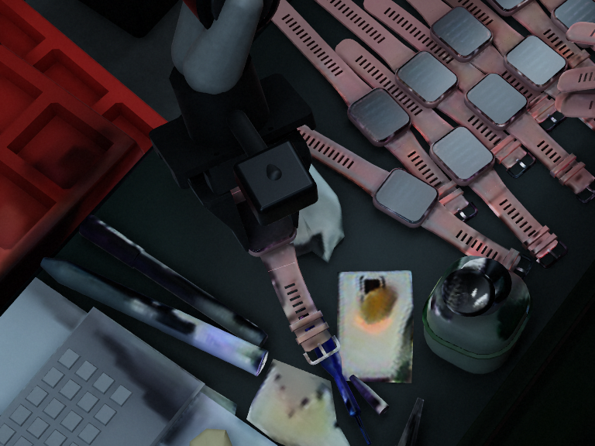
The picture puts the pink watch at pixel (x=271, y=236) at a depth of 4 feet.
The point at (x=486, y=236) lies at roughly 4 feet from the camera.
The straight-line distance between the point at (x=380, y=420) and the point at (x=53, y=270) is 1 foot.
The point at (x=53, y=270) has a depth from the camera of 4 feet.
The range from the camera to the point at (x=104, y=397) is 4 feet.
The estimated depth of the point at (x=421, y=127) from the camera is 5 feet.
